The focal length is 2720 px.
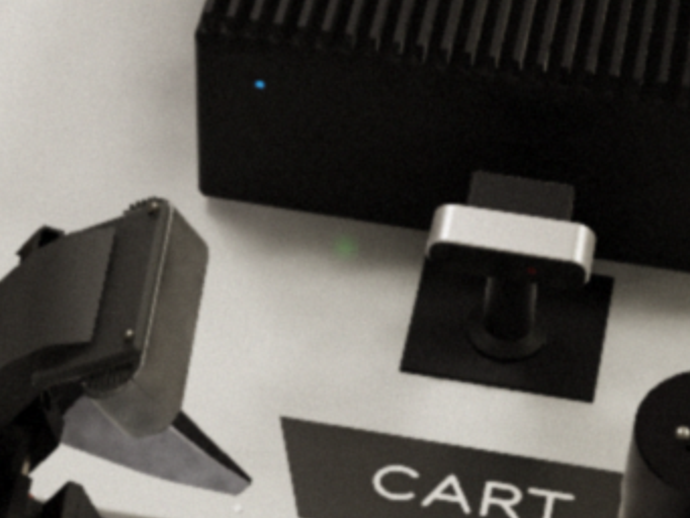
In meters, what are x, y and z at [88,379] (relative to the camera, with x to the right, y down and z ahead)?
(-0.077, 0.036, 0.818)

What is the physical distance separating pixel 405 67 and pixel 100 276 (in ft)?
1.76

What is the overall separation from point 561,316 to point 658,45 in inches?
5.92

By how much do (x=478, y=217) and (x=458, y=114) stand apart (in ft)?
0.28

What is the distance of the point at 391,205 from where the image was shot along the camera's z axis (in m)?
1.43

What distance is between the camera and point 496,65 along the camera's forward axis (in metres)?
1.35

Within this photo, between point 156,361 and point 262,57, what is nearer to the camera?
point 156,361

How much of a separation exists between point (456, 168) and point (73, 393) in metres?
0.50

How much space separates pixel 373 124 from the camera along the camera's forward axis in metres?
1.39

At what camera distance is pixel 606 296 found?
55.80 inches

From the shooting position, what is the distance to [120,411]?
2.680 feet

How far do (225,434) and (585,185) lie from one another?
0.22m

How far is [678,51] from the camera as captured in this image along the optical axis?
136.2 centimetres

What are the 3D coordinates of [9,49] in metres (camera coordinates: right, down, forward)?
(-0.189, -0.118, 1.535)

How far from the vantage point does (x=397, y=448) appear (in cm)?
135.2

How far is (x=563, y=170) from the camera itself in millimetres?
1383

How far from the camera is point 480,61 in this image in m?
1.35

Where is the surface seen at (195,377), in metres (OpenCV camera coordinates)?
(-0.076, 0.060, 1.380)

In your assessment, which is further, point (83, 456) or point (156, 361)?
point (83, 456)

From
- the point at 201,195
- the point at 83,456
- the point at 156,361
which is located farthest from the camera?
the point at 201,195

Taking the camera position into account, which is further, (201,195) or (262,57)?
(201,195)

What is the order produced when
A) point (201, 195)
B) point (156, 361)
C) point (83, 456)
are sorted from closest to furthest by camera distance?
1. point (156, 361)
2. point (83, 456)
3. point (201, 195)

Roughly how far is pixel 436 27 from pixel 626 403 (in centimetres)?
21.3
